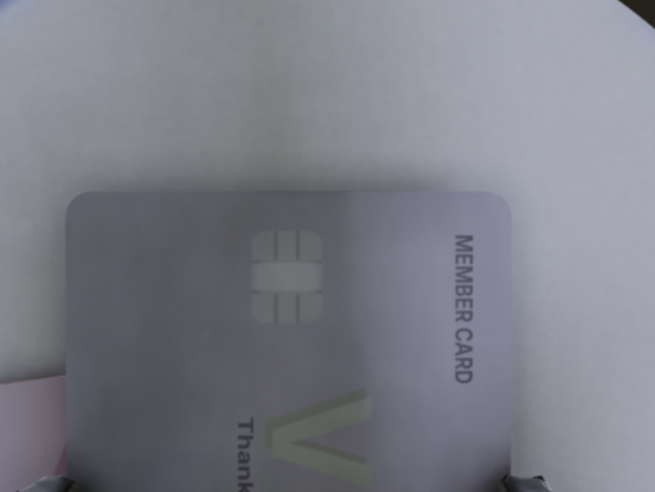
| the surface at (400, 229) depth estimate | 0.116 metres |
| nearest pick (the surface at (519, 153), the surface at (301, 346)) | The surface at (301, 346) |
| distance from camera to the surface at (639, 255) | 0.158 metres |
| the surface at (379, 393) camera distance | 0.115 metres |
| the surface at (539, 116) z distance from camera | 0.156 metres |
